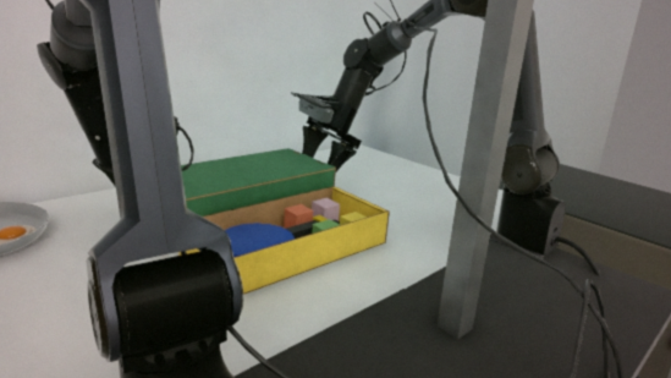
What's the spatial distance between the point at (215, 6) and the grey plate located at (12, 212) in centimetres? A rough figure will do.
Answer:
54
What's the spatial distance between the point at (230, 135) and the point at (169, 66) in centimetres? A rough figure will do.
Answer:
21
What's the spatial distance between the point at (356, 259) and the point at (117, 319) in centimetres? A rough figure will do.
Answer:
46
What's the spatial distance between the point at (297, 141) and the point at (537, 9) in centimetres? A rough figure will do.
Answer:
128
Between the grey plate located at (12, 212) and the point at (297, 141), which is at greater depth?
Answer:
point at (297, 141)
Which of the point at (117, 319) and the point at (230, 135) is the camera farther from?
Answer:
point at (230, 135)
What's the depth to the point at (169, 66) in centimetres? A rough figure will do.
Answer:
97
